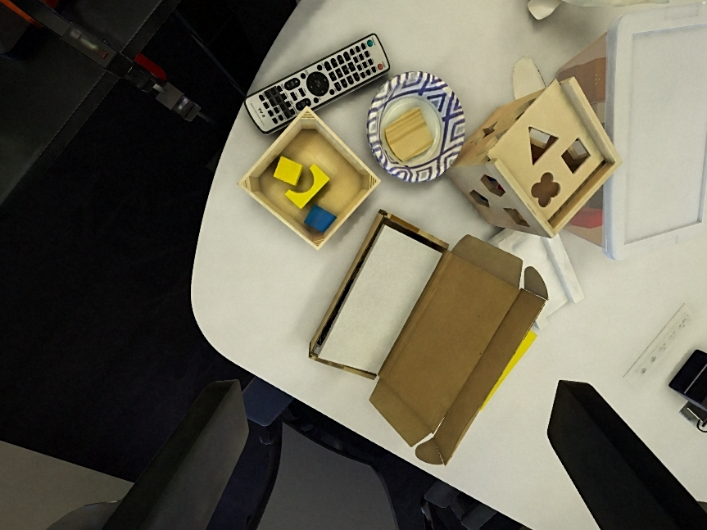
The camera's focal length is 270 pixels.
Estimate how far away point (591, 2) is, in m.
0.389
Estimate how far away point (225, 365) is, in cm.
121.3
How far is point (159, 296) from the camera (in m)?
1.094
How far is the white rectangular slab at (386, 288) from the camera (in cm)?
43.2
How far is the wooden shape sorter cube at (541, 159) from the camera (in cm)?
40.4
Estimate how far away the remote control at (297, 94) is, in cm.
36.9
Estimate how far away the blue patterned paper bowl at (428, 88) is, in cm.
41.2
